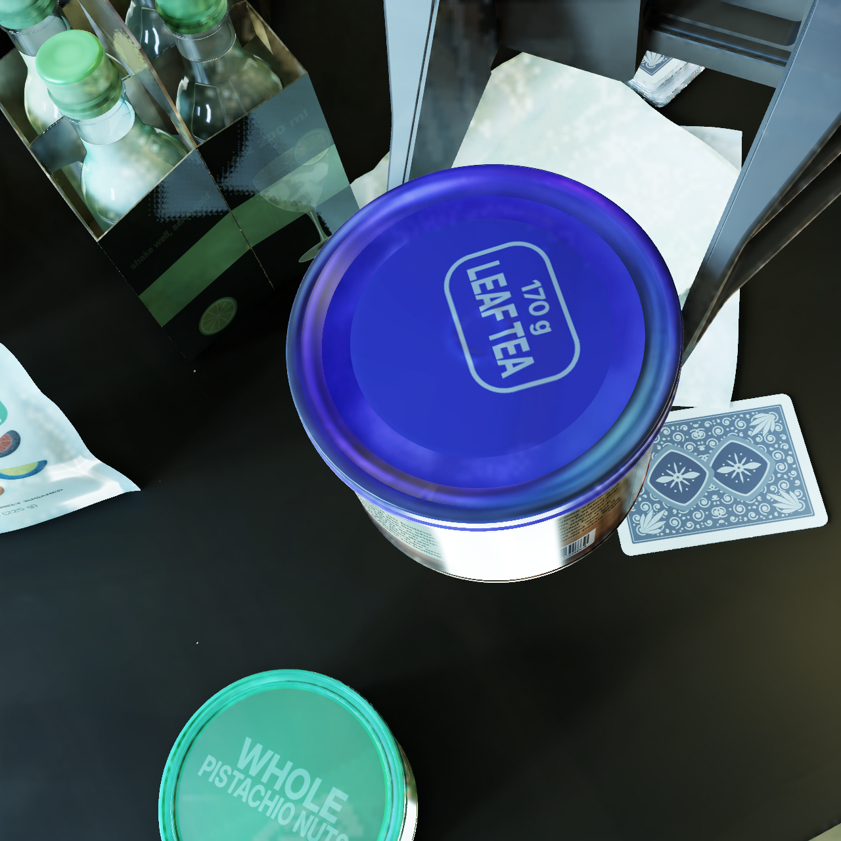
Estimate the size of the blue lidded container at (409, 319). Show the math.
True size ≈ 8.7 cm
Edge pixels: (285, 348), (683, 348)
Size in pixels = 683 - 285 = 398 px
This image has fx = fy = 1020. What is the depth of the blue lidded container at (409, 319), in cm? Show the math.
Distance = focal length * true size / size in pixels = 1020 * 8.7 / 398 = 22.3 cm
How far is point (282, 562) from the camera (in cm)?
45.3
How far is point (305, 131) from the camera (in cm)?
43.6
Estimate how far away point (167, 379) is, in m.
0.50
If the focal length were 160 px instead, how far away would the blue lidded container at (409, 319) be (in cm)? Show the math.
Distance = focal length * true size / size in pixels = 160 * 8.7 / 398 = 3.5 cm
